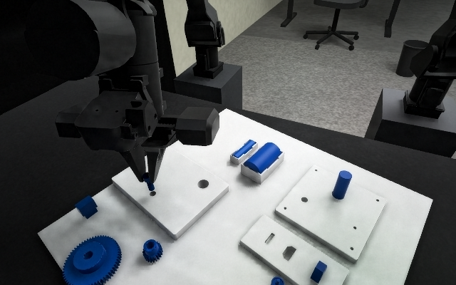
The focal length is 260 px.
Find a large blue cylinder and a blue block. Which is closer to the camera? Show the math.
Large blue cylinder: at (258, 160), depth ≈ 39.6 cm
Blue block: at (87, 210), depth ≈ 35.9 cm
Depths: 35.9 < 39.6
Closer to the camera: blue block
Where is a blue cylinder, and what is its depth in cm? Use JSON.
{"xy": [342, 181], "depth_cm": 34.5}
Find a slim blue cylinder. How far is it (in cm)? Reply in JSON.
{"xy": [246, 146], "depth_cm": 44.8}
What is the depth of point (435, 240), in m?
0.330
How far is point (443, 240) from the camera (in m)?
0.330
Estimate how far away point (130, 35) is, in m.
0.230
